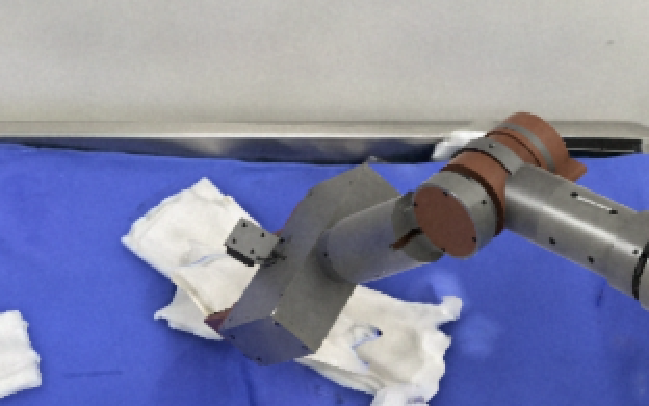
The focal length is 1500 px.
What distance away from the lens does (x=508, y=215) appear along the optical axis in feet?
3.125

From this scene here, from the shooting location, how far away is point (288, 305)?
41.26 inches

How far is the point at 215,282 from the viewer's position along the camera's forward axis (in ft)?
3.937

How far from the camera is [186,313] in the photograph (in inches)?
49.28

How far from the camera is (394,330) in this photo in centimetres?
124.4

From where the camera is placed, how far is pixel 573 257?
0.931 m

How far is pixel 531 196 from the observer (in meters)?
0.942
